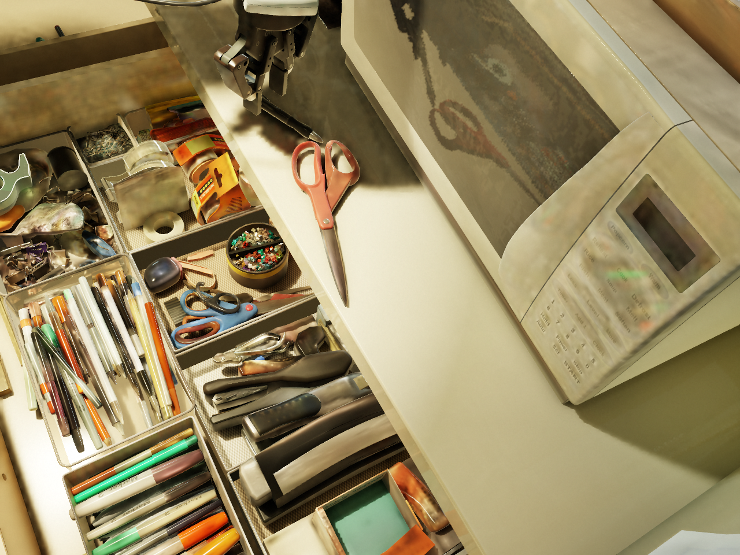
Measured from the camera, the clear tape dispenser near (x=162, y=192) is 887 mm away.
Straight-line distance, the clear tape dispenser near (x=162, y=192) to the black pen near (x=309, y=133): 246 mm.
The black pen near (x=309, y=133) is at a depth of 764 mm.
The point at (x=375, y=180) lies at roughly 760 mm from the camera.
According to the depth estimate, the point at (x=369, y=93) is 815 mm from the camera.
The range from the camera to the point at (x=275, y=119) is 784 mm.
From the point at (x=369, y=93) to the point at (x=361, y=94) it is 16 mm.
